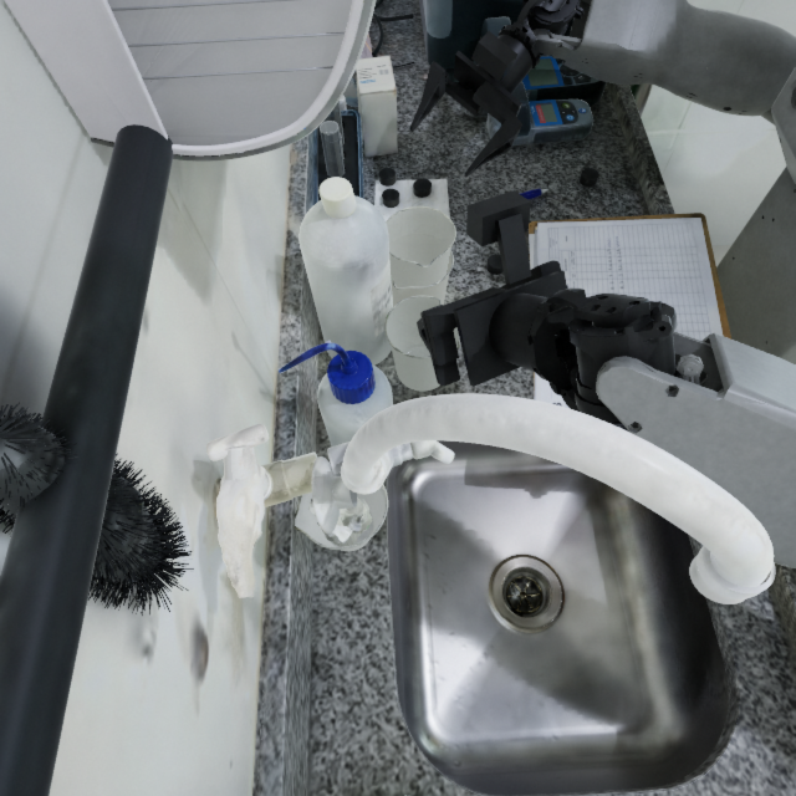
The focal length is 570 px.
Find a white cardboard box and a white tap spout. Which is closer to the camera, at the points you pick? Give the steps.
White cardboard box: pixel (382, 116), depth: about 81.7 cm
White tap spout: pixel (669, 486), depth: about 16.9 cm
Comparison: 16.9 < 81.7
Closer to the camera: white tap spout
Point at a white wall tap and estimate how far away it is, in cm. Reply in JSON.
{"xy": [275, 479], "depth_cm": 39.0}
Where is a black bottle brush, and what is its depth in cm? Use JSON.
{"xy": [134, 549], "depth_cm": 22.3}
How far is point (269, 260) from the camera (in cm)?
58.7
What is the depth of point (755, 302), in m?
0.740
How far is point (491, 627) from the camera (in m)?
0.711
